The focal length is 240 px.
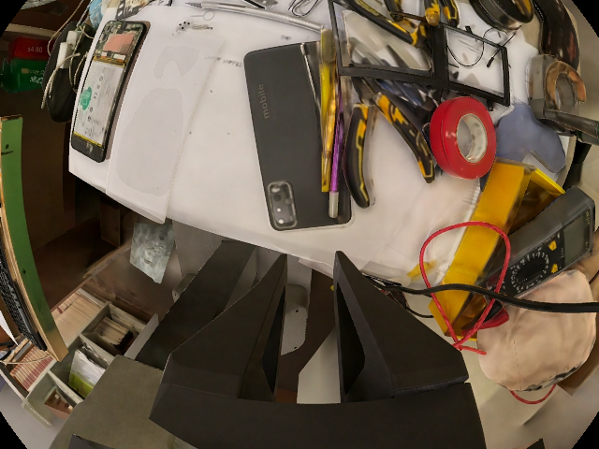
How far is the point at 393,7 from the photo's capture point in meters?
0.138

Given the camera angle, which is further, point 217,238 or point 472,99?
point 217,238

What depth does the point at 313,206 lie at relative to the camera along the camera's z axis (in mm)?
214

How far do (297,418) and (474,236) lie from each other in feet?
0.746

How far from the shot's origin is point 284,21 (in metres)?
0.158

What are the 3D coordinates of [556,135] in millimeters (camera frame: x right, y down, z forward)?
(304, -106, 156)

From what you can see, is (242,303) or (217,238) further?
(217,238)

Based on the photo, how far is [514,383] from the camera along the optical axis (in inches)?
5.61

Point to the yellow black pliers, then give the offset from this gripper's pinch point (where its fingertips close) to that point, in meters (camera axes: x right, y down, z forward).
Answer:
(357, 126), offset (0.040, -0.096, 0.062)

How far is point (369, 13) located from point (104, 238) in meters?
1.346

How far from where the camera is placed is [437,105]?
170 mm

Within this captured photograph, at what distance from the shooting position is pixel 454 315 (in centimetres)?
18.6

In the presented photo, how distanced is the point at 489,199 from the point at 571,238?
98 mm

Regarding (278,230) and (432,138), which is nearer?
(432,138)

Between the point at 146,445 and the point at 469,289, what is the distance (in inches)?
15.50

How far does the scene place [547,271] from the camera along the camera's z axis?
14.5 cm

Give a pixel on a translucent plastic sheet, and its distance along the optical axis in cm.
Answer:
(172, 81), 17.1 cm

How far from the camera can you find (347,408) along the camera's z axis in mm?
36

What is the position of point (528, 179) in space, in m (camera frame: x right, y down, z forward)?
(0.183, -0.036, 0.131)
